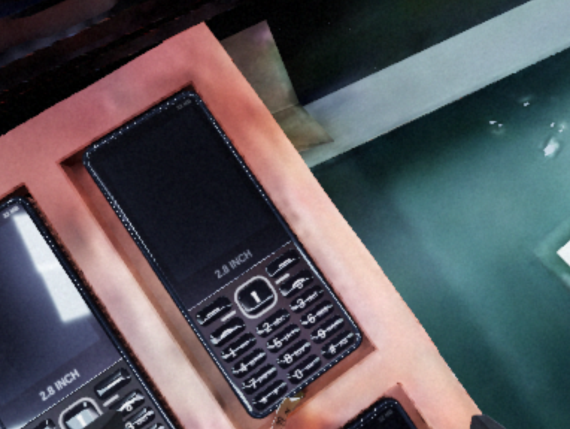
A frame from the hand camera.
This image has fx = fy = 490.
Of the pair the point at (533, 133) and the point at (66, 205), the one farther out is the point at (533, 133).
Checking the phone seen at (190, 211) against the point at (488, 262), the farther from the camera turns out to be the point at (488, 262).
The z-distance from the camera to the point at (394, 241) is 31.7 centimeters.
Judging by eye, the point at (281, 148) is 20.2 centimeters from the camera.
